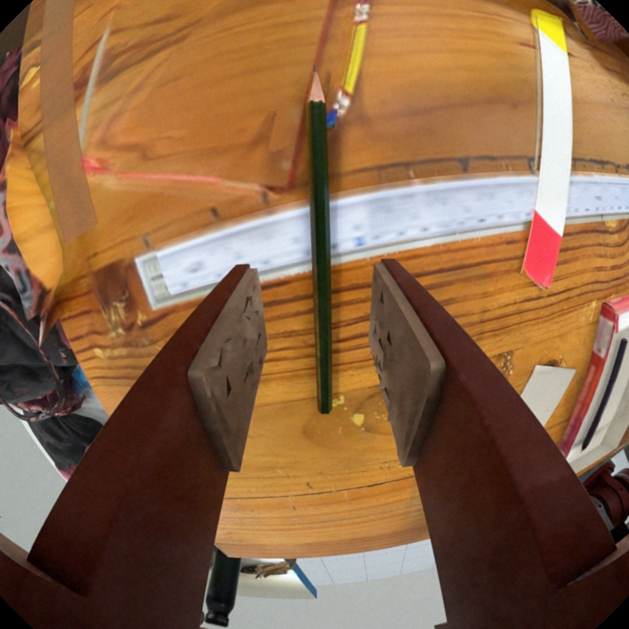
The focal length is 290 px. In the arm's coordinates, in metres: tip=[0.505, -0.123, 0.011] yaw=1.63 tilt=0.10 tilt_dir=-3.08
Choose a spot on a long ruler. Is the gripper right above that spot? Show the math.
Long ruler: pixel (365, 212)
Spot straight below the gripper: (316, 266)
Offset right in the picture ~ 0.021 m
Offset up in the picture ~ 0.021 m
Picture right, in the arm's axes = (cos(yaw), sin(yaw)) = (cos(1.63), sin(1.63)) = (-0.059, 0.998)
Picture up, in the arm's axes = (-sin(yaw), cos(yaw)) = (-0.998, -0.059)
Move = offset right * picture right + offset up * picture up = 0.021 * (-0.059, 0.998) + 0.021 * (-0.998, -0.059) = (-0.022, 0.020) m
Goal = tip + move = (0.505, -0.123) + (-0.022, 0.020) = (0.483, -0.103) m
Length of the move = sqrt((-0.022)**2 + 0.020**2) = 0.030 m
Lined up (within 0.02 m)? 0.030 >= 0.02, so no
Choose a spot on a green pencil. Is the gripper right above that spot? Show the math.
Green pencil: pixel (322, 240)
Spot straight below the gripper: (316, 266)
Offset right in the picture ~ 0.004 m
Offset up in the picture ~ 0.010 m
Picture right, in the arm's axes = (cos(yaw), sin(yaw)) = (cos(1.63), sin(1.63)) = (-0.059, 0.998)
Picture up, in the arm's axes = (-sin(yaw), cos(yaw)) = (-0.998, -0.059)
Move = offset right * picture right + offset up * picture up = 0.004 * (-0.059, 0.998) + 0.010 * (-0.998, -0.059) = (-0.010, 0.003) m
Goal = tip + move = (0.505, -0.123) + (-0.010, 0.003) = (0.495, -0.120) m
Length of the move = sqrt((-0.010)**2 + 0.003**2) = 0.010 m
Lined up (within 0.02 m)? 0.010 < 0.02, so yes
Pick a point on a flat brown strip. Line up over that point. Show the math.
Flat brown strip: pixel (73, 205)
Spot straight below the gripper: (316, 266)
Offset right in the picture ~ -0.125 m
Offset up in the picture ~ 0.041 m
Picture right, in the arm's axes = (cos(yaw), sin(yaw)) = (cos(1.63), sin(1.63)) = (-0.059, 0.998)
Picture up, in the arm's axes = (-sin(yaw), cos(yaw)) = (-0.998, -0.059)
Move = offset right * picture right + offset up * picture up = -0.125 * (-0.059, 0.998) + 0.041 * (-0.998, -0.059) = (-0.034, -0.127) m
Goal = tip + move = (0.505, -0.123) + (-0.034, -0.127) = (0.471, -0.250) m
Length of the move = sqrt((-0.034)**2 + (-0.127)**2) = 0.131 m
Lined up already (within 0.02 m)? 0.131 >= 0.02, so no
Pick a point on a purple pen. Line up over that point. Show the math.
Purple pen: pixel (602, 403)
Spot straight below the gripper: (316, 266)
Offset right in the picture ~ 0.245 m
Offset up in the picture ~ -0.113 m
Picture right, in the arm's axes = (cos(yaw), sin(yaw)) = (cos(1.63), sin(1.63)) = (-0.059, 0.998)
Picture up, in the arm's axes = (-sin(yaw), cos(yaw)) = (-0.998, -0.059)
Move = offset right * picture right + offset up * picture up = 0.245 * (-0.059, 0.998) + (-0.113) * (-0.998, -0.059) = (0.098, 0.251) m
Goal = tip + move = (0.505, -0.123) + (0.098, 0.251) = (0.603, 0.128) m
Length of the move = sqrt(0.098**2 + 0.251**2) = 0.269 m
Lined up already (within 0.02 m)? 0.269 >= 0.02, so no
